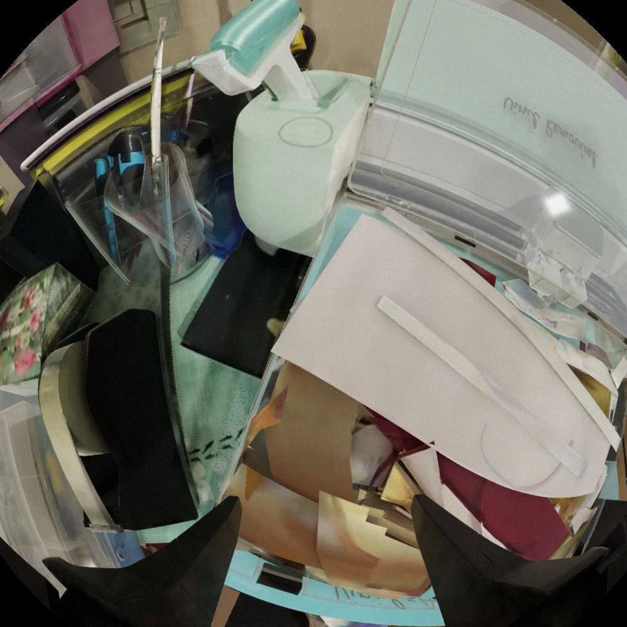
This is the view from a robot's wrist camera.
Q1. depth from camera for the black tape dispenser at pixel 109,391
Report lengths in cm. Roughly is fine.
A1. Around 16 cm.

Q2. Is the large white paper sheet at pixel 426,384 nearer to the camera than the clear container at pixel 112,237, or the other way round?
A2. The large white paper sheet is nearer.

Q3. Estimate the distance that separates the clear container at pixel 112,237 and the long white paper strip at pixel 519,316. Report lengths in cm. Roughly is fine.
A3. Straight line: 32 cm.

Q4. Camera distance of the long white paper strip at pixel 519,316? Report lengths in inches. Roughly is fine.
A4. The long white paper strip at pixel 519,316 sits about 6 in away.

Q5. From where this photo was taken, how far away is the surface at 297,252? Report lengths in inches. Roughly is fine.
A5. It's roughly 10 in from the lens.

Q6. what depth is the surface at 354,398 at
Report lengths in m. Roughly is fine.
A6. Roughly 0.14 m.

